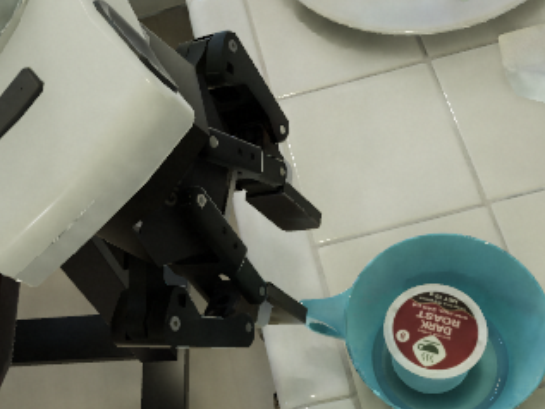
For my depth test, please say which of pixel (244, 66) and the coffee pod near (446, 332) is the farther object. the coffee pod near (446, 332)
What depth would a depth sensor at the camera report for pixel (198, 43)? 0.349 m
Find the distance between pixel (220, 286) and the camera. 0.353 m
How far into the scene is pixel (320, 196), counting from the camera? 0.515 m
So how far away from us is pixel (437, 134) in this picture? 0.526 m
How far does the camera sit from pixel (471, 320)? 0.412 m
